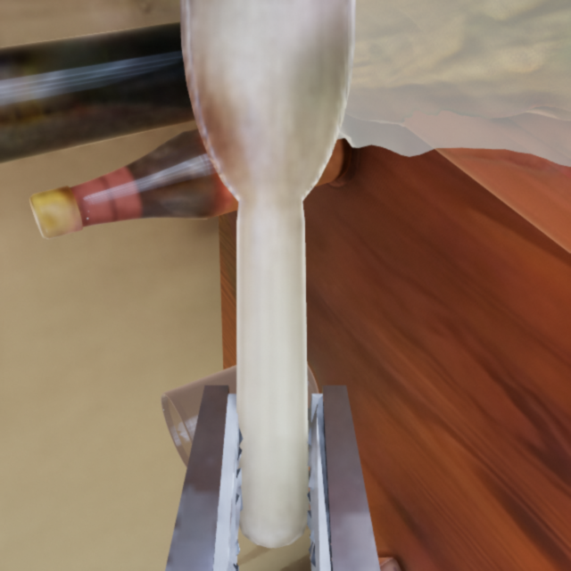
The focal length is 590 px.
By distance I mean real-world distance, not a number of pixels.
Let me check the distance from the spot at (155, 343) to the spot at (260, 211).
about 914 mm
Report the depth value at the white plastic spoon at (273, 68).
about 111 mm
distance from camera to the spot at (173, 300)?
about 944 mm
